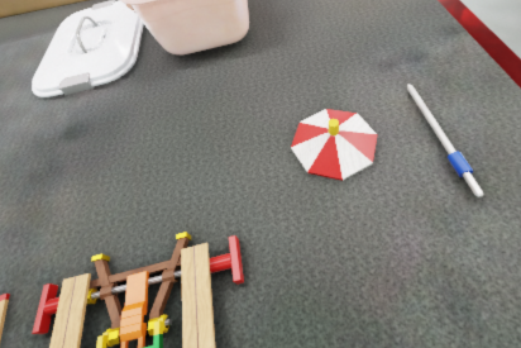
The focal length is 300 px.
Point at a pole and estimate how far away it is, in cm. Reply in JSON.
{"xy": [462, 170], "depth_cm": 35.3}
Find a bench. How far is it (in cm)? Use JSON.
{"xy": [73, 309], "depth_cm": 32.5}
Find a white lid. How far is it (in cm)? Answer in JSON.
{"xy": [95, 57], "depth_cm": 61.7}
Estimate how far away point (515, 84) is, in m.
0.429
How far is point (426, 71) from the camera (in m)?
0.471
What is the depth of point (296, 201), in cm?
38.0
